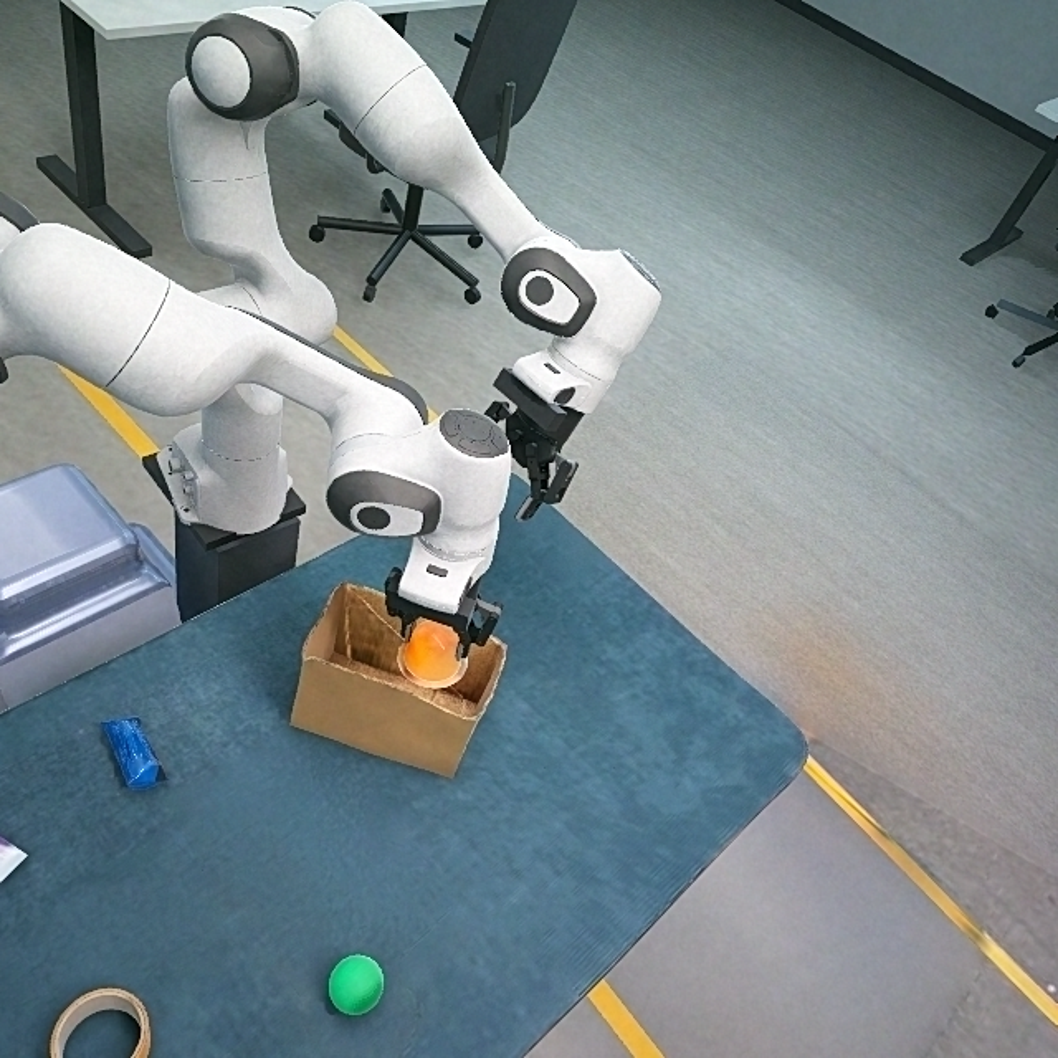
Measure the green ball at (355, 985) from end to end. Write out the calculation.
Actual span ≈ 5.7 cm
Opposite edges: (329, 985), (383, 985)
Span in the image = 383 - 329 = 54 px
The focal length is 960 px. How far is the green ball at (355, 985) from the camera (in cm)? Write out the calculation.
Distance from the camera = focal length · actual span / span in the image = 960 · 5.7 / 54 = 101.3 cm
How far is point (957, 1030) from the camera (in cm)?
200.5
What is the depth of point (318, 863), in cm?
115.7
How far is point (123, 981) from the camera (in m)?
1.02
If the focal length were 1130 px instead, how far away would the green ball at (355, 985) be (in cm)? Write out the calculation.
Distance from the camera = focal length · actual span / span in the image = 1130 · 5.7 / 54 = 119.3 cm
